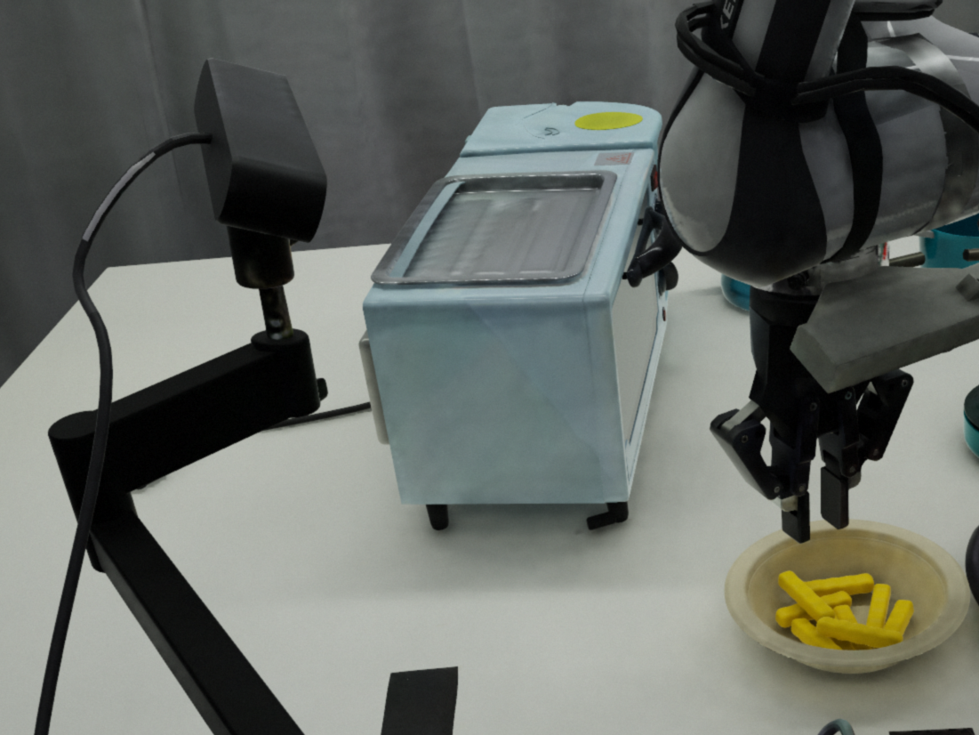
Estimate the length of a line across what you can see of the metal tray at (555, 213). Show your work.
Actual span: about 16.0 cm
Edge pixels: (401, 230), (600, 224)
Span in pixels = sqrt((600 - 401)^2 + (230 - 224)^2) = 199 px
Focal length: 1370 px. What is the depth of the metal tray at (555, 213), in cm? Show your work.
Distance = focal length * actual span / span in pixels = 1370 * 16.0 / 199 = 110.2 cm
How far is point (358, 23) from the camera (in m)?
1.727
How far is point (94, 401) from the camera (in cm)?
137.3
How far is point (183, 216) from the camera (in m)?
1.847
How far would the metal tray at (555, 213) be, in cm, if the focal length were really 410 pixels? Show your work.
Distance = focal length * actual span / span in pixels = 410 * 16.0 / 199 = 33.0 cm
